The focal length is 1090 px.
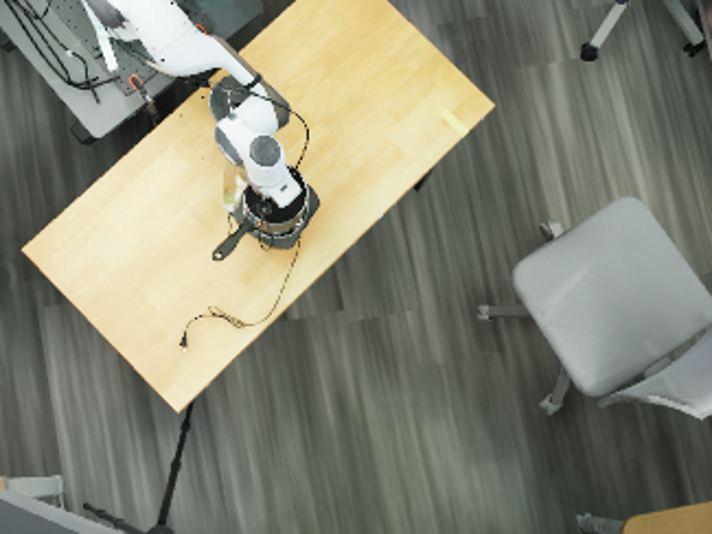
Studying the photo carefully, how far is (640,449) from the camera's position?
3.615 metres

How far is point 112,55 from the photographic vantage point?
9.563 ft

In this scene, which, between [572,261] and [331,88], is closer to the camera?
[331,88]

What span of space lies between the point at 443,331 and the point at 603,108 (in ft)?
3.178

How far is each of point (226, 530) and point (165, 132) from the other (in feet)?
4.354

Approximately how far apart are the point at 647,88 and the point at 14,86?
2.187m

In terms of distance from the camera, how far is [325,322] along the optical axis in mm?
3608

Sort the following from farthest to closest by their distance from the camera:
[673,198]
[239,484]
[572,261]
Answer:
[673,198], [239,484], [572,261]

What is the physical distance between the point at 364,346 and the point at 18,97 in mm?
1455

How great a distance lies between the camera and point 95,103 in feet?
9.599

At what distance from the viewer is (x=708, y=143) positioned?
3835 mm

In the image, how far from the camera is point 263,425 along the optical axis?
3528mm

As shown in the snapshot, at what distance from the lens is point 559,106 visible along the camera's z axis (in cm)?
381.7

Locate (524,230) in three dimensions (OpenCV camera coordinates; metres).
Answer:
(0.570, -0.122, 3.723)

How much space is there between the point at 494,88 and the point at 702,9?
73.8 centimetres

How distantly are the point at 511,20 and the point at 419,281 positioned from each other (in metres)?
0.989

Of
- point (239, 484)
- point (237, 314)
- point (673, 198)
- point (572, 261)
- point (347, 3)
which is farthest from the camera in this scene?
point (673, 198)

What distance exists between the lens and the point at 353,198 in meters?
2.936

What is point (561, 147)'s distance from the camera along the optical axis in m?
3.789

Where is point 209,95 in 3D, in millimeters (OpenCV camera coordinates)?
(-401, -469, 2958)

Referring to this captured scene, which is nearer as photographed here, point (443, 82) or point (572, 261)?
point (443, 82)

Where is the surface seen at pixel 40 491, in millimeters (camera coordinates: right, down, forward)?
(-877, 625, 2965)

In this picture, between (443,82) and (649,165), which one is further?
(649,165)
